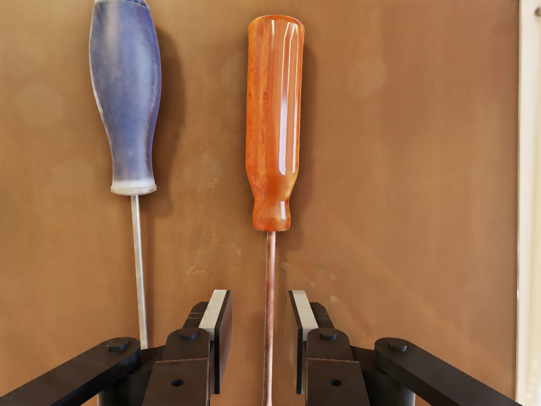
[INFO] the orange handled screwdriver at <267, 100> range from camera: 14.8 cm
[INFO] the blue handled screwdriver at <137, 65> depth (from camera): 14.3 cm
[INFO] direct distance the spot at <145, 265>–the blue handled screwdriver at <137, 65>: 9.0 cm
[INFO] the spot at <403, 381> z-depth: 9.2 cm
